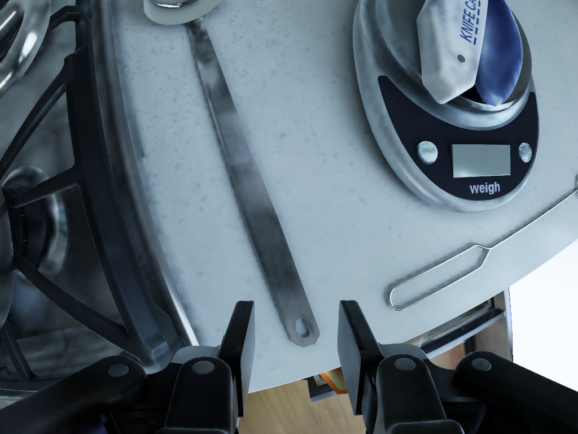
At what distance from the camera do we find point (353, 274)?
7.48 inches

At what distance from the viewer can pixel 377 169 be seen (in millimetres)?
188

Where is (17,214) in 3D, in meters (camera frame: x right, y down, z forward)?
(-0.220, -0.002, 0.170)

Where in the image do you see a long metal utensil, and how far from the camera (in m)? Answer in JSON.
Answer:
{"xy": [272, 257], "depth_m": 0.185}

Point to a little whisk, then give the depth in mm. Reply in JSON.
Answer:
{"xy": [475, 268], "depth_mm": 189}

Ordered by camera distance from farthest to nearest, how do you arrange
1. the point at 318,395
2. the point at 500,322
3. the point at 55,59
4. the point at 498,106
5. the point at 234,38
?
the point at 500,322 > the point at 318,395 > the point at 55,59 > the point at 234,38 > the point at 498,106

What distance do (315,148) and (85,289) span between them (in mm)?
223

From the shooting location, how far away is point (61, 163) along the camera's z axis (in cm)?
20.8

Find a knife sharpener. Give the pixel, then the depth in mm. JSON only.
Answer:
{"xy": [491, 58], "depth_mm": 132}

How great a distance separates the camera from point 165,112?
184 mm

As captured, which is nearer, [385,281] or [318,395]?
[385,281]

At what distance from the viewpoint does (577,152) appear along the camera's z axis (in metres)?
0.193

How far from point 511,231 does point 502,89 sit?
0.387ft

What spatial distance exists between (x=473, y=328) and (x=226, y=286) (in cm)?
85.2

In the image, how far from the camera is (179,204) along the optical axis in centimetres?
18.6

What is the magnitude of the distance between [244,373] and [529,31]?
36.0 cm

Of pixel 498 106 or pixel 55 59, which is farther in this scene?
pixel 55 59

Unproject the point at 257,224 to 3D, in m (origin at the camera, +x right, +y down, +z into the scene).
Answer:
(-0.020, 0.004, 0.184)

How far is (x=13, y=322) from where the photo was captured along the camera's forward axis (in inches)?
8.30

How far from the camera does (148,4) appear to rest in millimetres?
153
